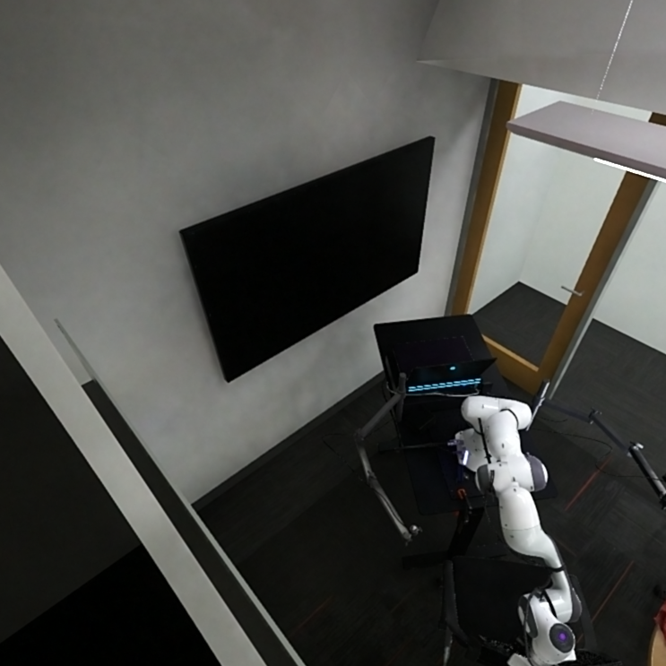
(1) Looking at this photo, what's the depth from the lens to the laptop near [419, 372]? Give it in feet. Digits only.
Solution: 6.3
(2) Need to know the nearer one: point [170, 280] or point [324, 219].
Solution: point [170, 280]
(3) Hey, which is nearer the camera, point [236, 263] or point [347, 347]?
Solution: point [236, 263]
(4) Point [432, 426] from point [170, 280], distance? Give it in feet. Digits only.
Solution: 4.3
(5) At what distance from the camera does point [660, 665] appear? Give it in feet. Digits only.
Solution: 4.8
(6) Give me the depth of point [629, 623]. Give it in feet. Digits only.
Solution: 7.1
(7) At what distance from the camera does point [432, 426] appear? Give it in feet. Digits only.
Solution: 6.8
